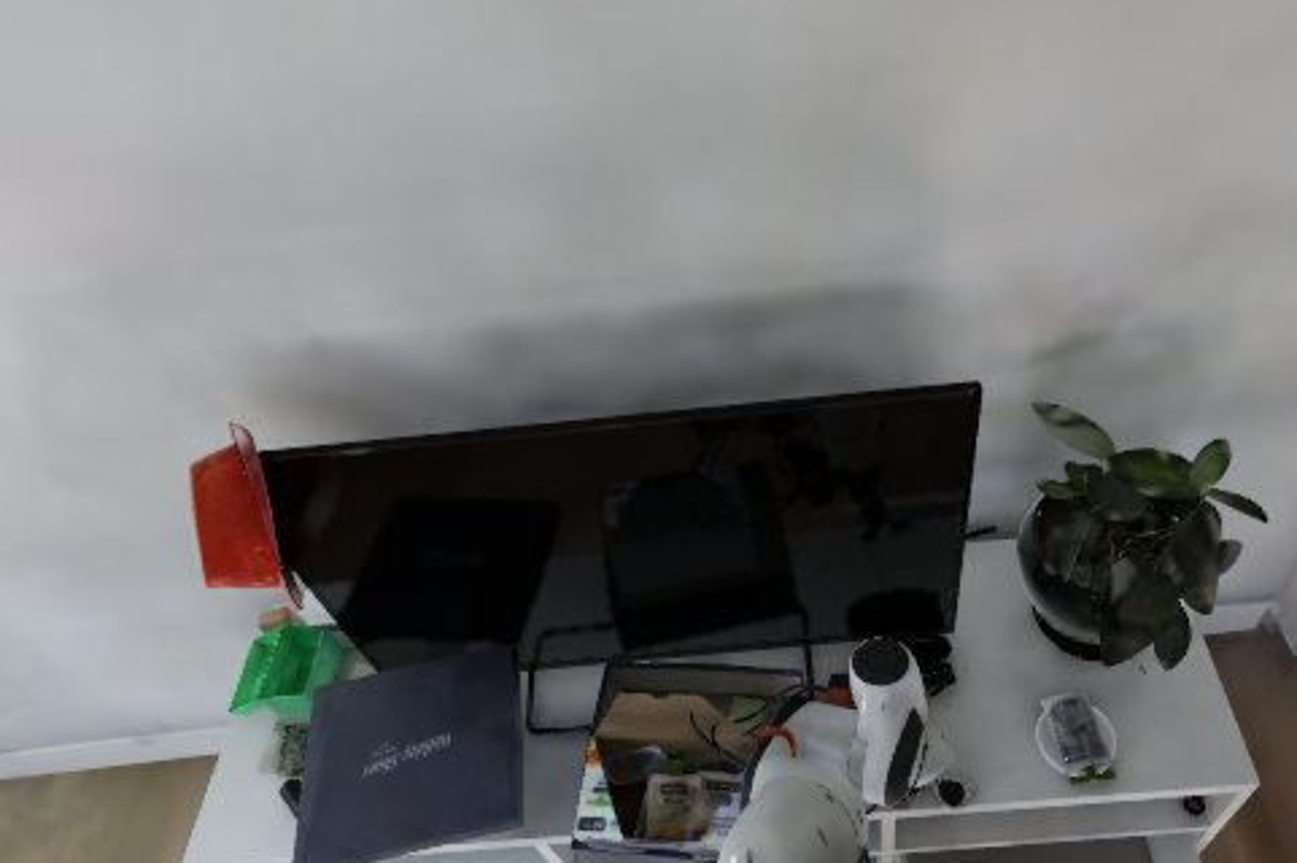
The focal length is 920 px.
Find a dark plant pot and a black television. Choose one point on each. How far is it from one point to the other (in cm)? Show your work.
Dark plant pot: at (1120, 591), depth ≈ 123.0 cm
Black television: at (368, 529), depth ≈ 123.5 cm
Difference in the image plane ≈ 101.0 cm
Depth difference = 123.5 − 123.0 = 0.5 cm
Total distance = √(difference in the image plane² + depth difference²) = √(101.0² + 0.5²) = 101.0 cm
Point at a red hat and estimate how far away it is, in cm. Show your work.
Position in the image: (233, 562)
Edge pixels: (197, 535), (272, 513)
Span in pixels = √((272 − 197)² + (535 − 513)²) = 78 px
Actual span ≈ 8.7 cm
Distance = focal length × actual span ÷ span in pixels = 920 × 8.7 ÷ 78 = 102.6 cm
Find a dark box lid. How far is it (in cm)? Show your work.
Position in the image: (432, 759)
Edge pixels: (302, 785), (522, 736)
Span in pixels = √((522 − 302)² + (785 − 736)²) = 225 px
Actual span ≈ 31.9 cm
Distance = focal length × actual span ÷ span in pixels = 920 × 31.9 ÷ 225 = 130.4 cm
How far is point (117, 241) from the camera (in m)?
1.105
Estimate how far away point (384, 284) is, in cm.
118.6
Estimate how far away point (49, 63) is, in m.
0.941
